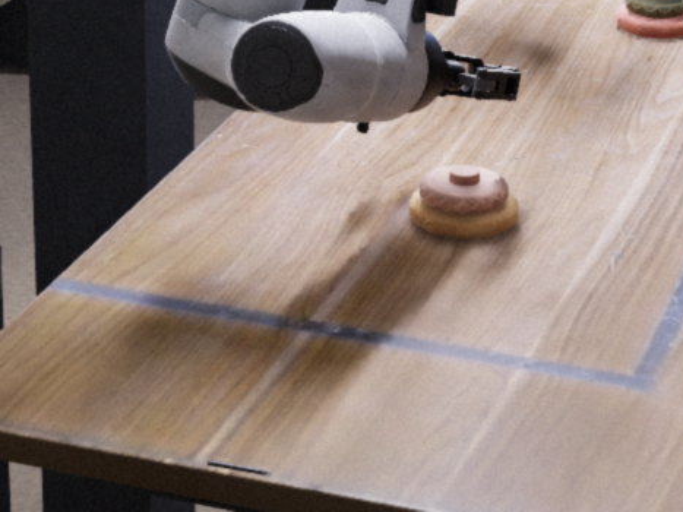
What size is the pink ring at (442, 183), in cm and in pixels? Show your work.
True size: about 7.5 cm
Opposite edges: (420, 190), (508, 190)
Size in pixels = 508 - 420 = 88 px
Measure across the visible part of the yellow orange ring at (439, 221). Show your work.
True size: about 9.2 cm
Opposite edges: (409, 213), (517, 216)
Size in pixels = sqrt((517 - 409)^2 + (216 - 213)^2) = 108 px
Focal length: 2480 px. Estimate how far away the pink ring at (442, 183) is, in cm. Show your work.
Distance from the camera = focal length * true size / size in pixels = 2480 * 7.5 / 88 = 211.4 cm
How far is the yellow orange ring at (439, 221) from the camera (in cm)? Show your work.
Distance from the camera = focal length * true size / size in pixels = 2480 * 9.2 / 108 = 211.3 cm
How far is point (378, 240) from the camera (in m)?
2.077
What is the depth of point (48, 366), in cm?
185.1
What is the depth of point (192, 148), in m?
2.889
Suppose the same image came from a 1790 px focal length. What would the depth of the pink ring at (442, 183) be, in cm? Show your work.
Distance from the camera = focal length * true size / size in pixels = 1790 * 7.5 / 88 = 152.6 cm
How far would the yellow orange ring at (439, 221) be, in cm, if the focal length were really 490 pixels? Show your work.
Distance from the camera = focal length * true size / size in pixels = 490 * 9.2 / 108 = 41.7 cm
